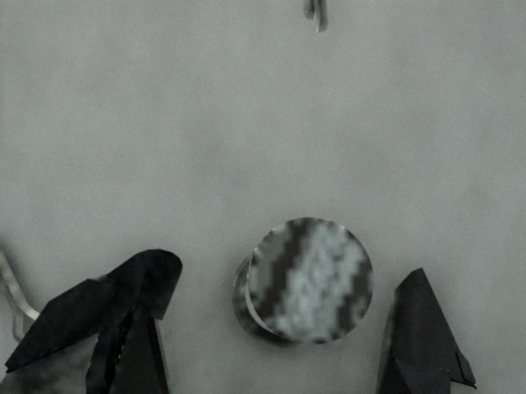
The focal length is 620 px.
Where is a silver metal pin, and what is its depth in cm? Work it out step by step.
Pixel: (307, 256)
Opposite edges: (293, 219), (309, 344)
Size in the image = √((309 - 293)² + (344 - 219)²) = 126 px
Actual size ≈ 2.0 cm
Distance from the camera = focal length × actual size / size in the image = 620 × 2.0 / 126 = 9.8 cm
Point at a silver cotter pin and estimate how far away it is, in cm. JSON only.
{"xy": [323, 23], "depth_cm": 10.6}
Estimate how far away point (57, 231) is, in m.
0.160
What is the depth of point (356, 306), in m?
0.095
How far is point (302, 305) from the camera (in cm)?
9.5
